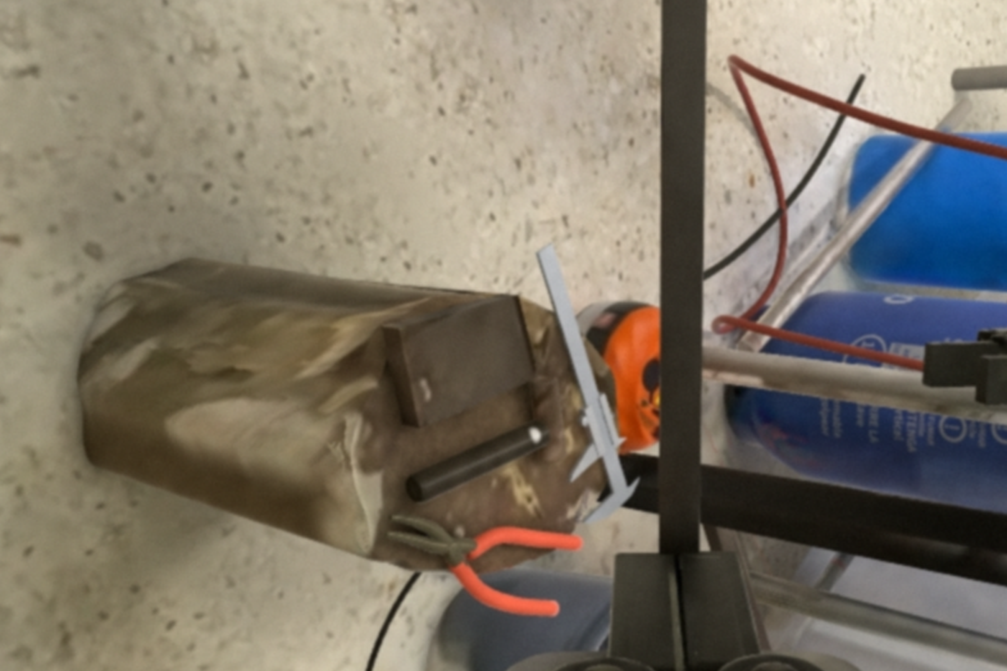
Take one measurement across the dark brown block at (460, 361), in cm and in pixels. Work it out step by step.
Actual span ≈ 6.7 cm
Endpoints: (446, 308), (472, 404)
Span in pixels = √((472 - 446)² + (404 - 308)²) = 99 px
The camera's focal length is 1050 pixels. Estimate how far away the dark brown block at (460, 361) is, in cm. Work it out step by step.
Depth = focal length × actual span / span in pixels = 1050 × 6.7 / 99 = 71.1 cm
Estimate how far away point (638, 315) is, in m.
1.294
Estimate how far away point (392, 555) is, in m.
0.694
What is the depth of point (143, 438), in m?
0.845
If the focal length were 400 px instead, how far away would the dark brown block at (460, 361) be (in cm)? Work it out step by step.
Depth = focal length × actual span / span in pixels = 400 × 6.7 / 99 = 27.1 cm
